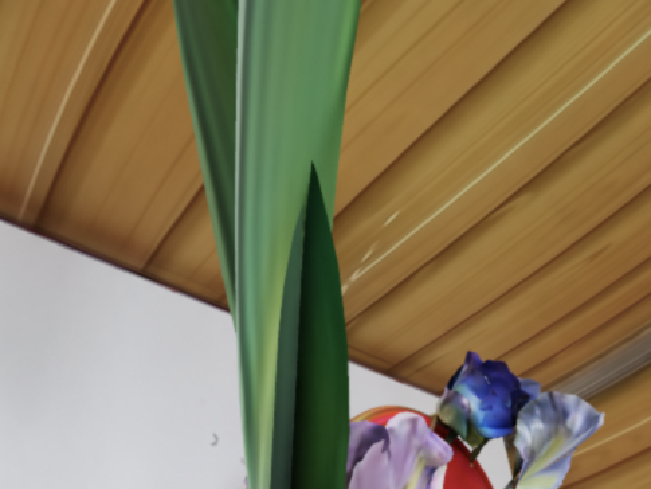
est. distance the blue purple iris @ (x=542, y=423) to the blue rose @ (x=485, y=388)	51 millimetres
point (x=628, y=124) depth	410 millimetres
3D dist point (x=571, y=183) to point (x=18, y=186)	510 millimetres
point (x=191, y=360)–point (x=465, y=268) distance	295 millimetres
the blue purple iris @ (x=542, y=423) z distance from camera	319 millimetres
camera range to the blue rose @ (x=485, y=388)	329 millimetres
